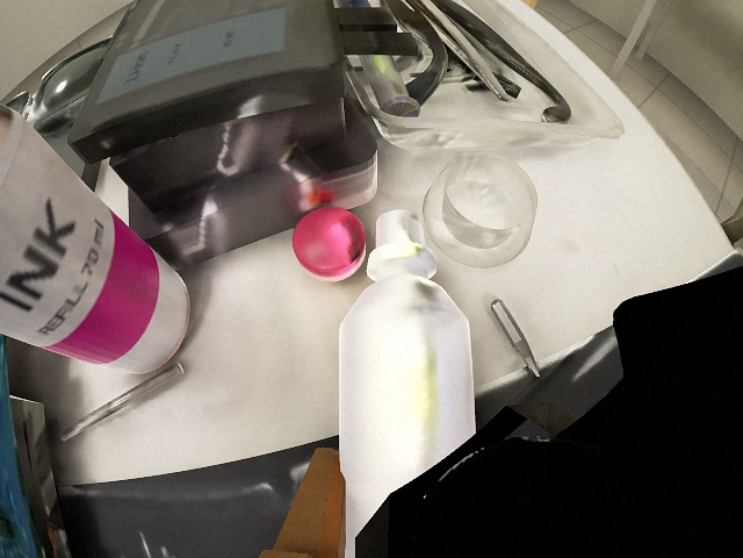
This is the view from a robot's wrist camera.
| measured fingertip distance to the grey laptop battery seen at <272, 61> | 9.9 centimetres |
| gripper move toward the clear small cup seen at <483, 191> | 3.1 centimetres right; 7.0 centimetres up; 5.4 centimetres forward |
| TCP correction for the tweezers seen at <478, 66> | 3.6 centimetres right; 12.4 centimetres up |
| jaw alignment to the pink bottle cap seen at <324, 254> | 2.1 centimetres left; 4.8 centimetres up |
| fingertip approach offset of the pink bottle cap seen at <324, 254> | 3.6 centimetres |
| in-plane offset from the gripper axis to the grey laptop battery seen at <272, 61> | 3.0 centimetres left; 9.4 centimetres up |
